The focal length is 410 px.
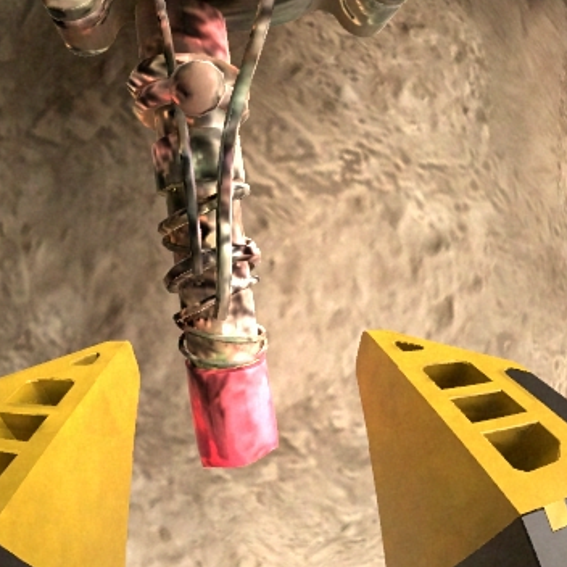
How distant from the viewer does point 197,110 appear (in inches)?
4.50

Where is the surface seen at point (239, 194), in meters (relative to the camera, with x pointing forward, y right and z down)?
(0.132, -0.014, -0.029)

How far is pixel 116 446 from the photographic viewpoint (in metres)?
0.077

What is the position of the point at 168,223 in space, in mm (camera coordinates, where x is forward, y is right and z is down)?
(128, -37, -20)

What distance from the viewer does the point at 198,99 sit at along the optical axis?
111 mm

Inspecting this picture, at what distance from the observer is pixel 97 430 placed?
0.221ft

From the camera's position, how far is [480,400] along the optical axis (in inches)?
2.54

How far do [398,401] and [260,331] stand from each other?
80 millimetres

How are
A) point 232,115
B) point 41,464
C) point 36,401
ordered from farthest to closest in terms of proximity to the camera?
point 232,115 → point 36,401 → point 41,464

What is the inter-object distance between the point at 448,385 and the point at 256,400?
2.88 inches

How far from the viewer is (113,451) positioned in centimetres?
7.5

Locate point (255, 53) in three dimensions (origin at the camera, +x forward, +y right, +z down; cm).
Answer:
(11.6, -0.7, -7.2)

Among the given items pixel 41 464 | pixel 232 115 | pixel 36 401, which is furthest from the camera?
pixel 232 115

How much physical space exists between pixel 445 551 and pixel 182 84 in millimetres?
127

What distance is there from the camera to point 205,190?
12.9 centimetres

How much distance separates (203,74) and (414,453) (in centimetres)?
11.0

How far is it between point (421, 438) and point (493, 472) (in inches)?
0.81

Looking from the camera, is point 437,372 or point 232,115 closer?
point 437,372

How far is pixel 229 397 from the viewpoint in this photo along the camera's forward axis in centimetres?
13.2

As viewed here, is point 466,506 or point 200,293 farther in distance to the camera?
point 200,293

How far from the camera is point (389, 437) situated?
0.260 feet

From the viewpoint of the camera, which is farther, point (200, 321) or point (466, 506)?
point (200, 321)

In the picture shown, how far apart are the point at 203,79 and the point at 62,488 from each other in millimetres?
109
